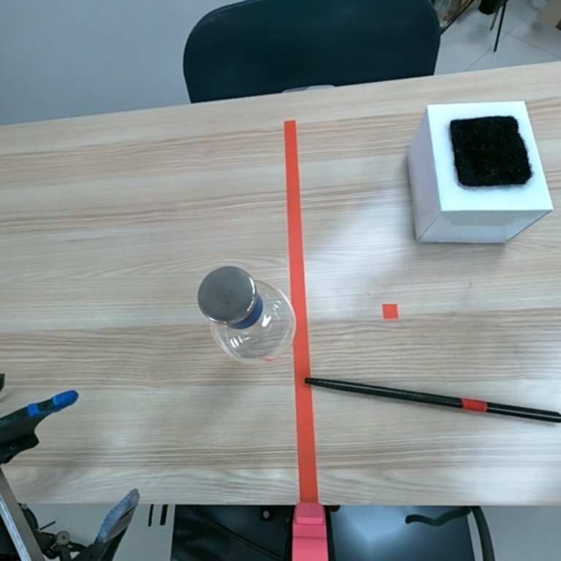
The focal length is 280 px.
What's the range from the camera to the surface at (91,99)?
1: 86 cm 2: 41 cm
1
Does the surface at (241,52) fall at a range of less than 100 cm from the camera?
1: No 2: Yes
2
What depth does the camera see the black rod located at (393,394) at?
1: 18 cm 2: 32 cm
2
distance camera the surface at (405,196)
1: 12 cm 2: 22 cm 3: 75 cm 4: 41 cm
4
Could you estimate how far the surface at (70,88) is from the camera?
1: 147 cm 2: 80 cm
2
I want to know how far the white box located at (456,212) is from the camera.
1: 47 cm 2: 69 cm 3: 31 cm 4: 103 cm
3
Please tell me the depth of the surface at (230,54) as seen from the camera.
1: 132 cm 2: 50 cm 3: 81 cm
2
